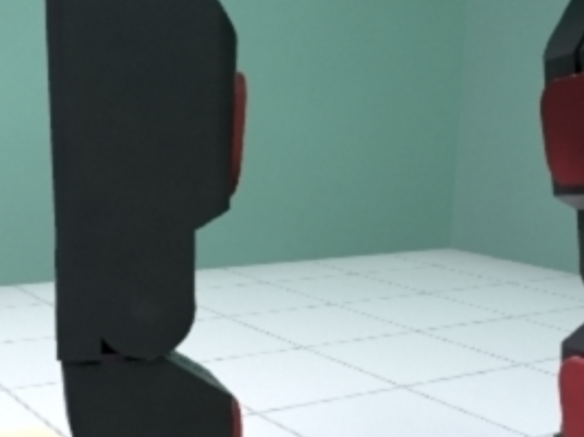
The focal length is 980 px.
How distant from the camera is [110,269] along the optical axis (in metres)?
0.198

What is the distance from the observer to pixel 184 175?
20.1 cm

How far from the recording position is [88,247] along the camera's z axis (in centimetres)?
19.7

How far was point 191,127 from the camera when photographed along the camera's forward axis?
20.1cm

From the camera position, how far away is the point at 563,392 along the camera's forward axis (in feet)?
0.855

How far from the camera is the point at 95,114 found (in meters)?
0.197

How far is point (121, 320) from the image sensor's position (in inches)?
7.80

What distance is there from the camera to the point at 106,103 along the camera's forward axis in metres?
0.197
